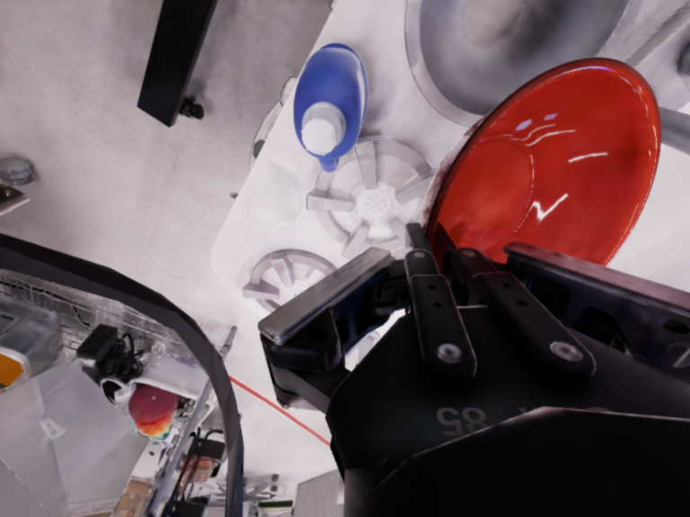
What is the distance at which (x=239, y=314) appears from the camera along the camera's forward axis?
1166 mm

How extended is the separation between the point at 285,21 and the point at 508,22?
0.470 metres

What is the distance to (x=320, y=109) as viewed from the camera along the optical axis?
166 millimetres

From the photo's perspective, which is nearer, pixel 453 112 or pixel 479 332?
pixel 479 332

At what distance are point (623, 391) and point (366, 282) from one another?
2.80 inches

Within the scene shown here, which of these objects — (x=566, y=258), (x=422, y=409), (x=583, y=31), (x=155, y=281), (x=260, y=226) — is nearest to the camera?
(x=422, y=409)

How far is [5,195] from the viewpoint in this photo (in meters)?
0.215

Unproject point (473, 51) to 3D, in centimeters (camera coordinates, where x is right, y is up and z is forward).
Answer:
(12.2, 19.6, 27.9)

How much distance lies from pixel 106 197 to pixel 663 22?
44.41 inches

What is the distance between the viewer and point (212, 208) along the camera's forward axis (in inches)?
33.71

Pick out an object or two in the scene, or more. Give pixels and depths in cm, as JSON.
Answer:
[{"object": "blue bottle", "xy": [349, 92], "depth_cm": 17.4}]

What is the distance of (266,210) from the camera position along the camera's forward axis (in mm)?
337

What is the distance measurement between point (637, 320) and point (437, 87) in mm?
244

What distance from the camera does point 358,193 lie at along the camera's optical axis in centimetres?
30.1

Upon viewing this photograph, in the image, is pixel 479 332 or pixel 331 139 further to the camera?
pixel 331 139

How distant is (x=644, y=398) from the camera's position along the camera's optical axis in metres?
0.062

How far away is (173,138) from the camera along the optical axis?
0.732 meters

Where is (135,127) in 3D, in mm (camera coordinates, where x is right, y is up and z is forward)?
(-514, 320, 722)
